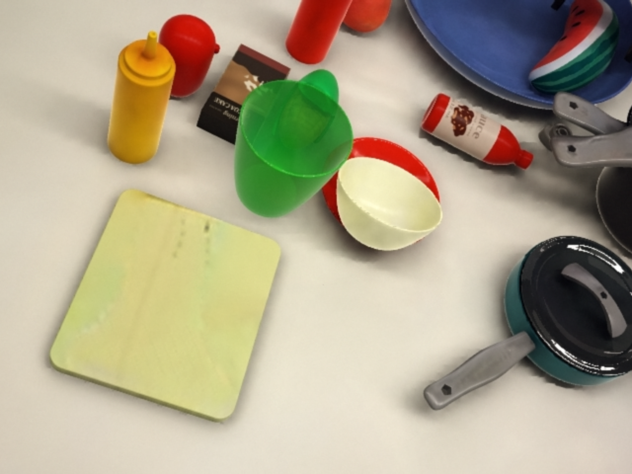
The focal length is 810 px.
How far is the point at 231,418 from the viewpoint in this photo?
503 millimetres

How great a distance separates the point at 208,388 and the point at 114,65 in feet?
0.844

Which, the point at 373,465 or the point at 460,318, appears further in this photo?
the point at 460,318

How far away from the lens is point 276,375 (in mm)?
526

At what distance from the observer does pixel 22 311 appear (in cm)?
49.6

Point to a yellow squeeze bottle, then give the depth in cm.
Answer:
[132, 96], 50.3 cm

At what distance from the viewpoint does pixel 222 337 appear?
51.8 centimetres

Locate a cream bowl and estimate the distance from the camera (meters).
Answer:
(384, 191), 0.603 meters

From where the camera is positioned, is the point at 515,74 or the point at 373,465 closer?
the point at 373,465

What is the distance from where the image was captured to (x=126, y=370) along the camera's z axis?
489 mm

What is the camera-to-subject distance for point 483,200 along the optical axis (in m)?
0.650

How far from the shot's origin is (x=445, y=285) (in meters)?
0.599

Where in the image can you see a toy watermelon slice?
(583, 57)

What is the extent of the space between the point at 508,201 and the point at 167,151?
0.907 ft

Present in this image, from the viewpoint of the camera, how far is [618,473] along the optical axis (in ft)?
1.864

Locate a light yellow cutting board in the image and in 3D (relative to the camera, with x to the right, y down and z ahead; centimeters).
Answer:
[131,312], at (-11.5, 4.7, 50.7)

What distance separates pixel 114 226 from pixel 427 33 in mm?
315

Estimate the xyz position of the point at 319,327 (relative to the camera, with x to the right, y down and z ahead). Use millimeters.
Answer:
(2, 62, 552)

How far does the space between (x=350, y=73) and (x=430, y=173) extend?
114 millimetres

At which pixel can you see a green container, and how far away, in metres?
(294, 164), 0.594 metres

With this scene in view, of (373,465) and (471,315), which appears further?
(471,315)

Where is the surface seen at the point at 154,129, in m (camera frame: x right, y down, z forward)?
(-0.107, -0.071, 0.539)
